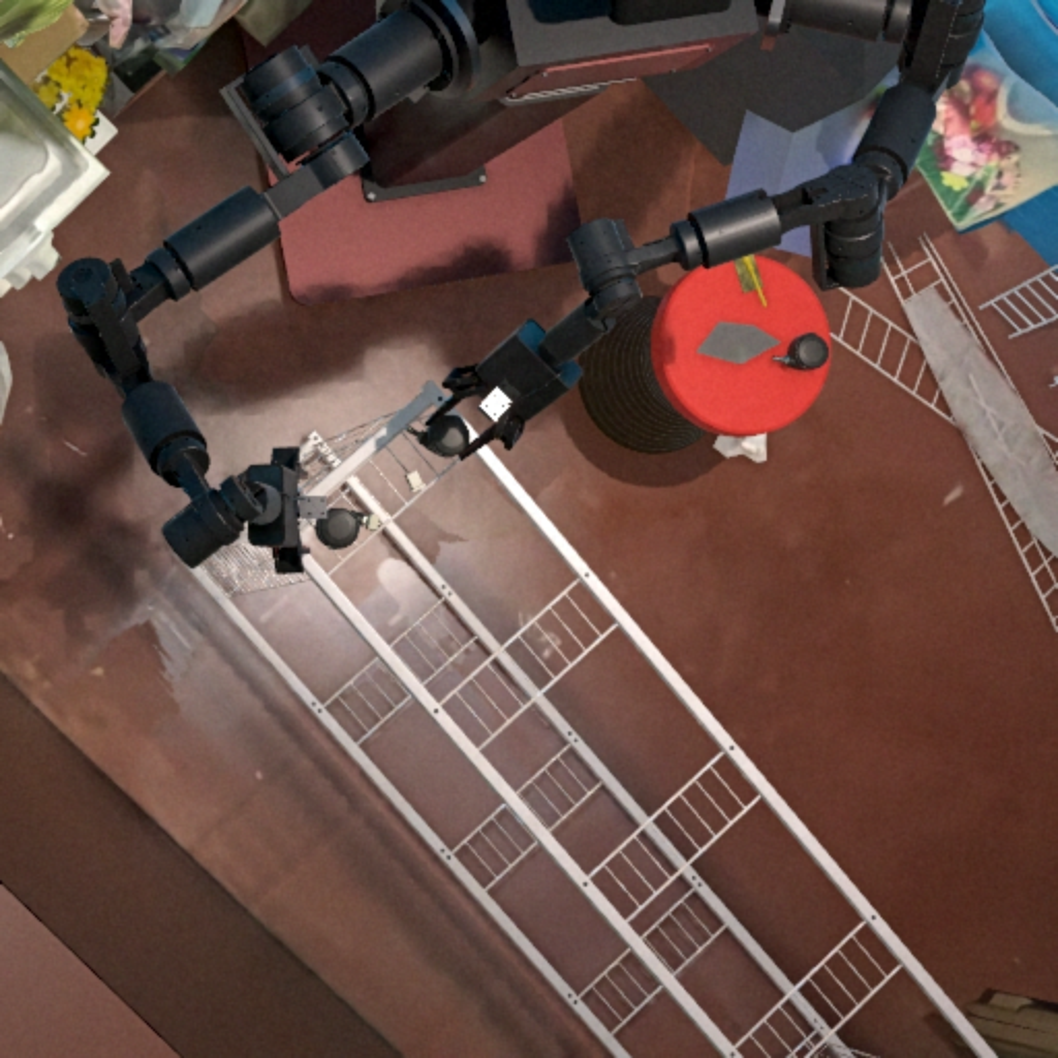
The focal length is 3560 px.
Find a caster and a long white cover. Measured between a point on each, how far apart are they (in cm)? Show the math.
Caster: pixel (447, 437), depth ≈ 448.0 cm
Long white cover: pixel (997, 403), depth ≈ 565.1 cm
Difference across the image ≈ 84.9 cm
Depth difference = 565.1 - 448.0 = 117.1 cm
Total distance = √(difference across the image² + depth difference²) = √(84.9² + 117.1²) = 144.6 cm
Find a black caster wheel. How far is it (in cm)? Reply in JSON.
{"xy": [341, 521], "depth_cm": 449.5}
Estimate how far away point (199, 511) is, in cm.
401.8
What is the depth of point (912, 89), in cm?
445.4
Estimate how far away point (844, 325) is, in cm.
561.4
